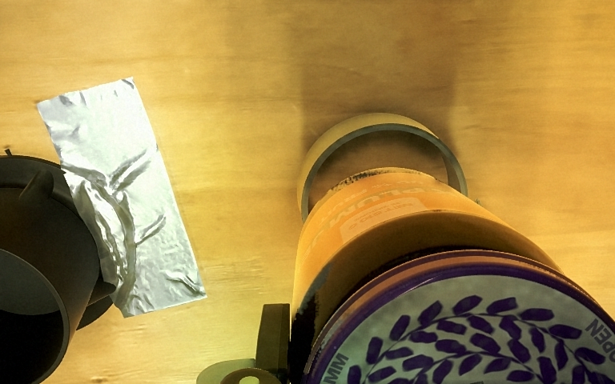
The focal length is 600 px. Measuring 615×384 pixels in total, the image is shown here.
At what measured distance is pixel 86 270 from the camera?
0.936 ft

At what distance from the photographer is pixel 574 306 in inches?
4.17

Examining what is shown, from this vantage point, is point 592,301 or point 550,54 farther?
point 550,54

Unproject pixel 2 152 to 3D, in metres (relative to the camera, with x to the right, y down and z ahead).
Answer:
(-0.150, -0.019, 0.294)

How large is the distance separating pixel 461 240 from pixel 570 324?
2.7cm

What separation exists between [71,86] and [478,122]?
201 mm

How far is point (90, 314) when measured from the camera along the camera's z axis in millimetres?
324

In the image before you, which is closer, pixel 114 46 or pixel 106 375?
pixel 114 46

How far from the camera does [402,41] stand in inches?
11.36

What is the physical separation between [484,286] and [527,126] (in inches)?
8.85

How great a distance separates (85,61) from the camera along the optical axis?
0.922 feet

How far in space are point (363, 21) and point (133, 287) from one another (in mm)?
184

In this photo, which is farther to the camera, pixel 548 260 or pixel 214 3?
pixel 214 3

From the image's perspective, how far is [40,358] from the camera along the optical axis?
28.2 centimetres

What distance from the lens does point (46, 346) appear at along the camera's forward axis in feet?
0.956

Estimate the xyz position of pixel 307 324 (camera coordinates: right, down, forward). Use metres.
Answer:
(0.000, 0.029, 0.132)

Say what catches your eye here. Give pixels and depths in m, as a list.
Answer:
- tape roll (347, 127): 0.288 m

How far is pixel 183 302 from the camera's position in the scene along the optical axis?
0.331m
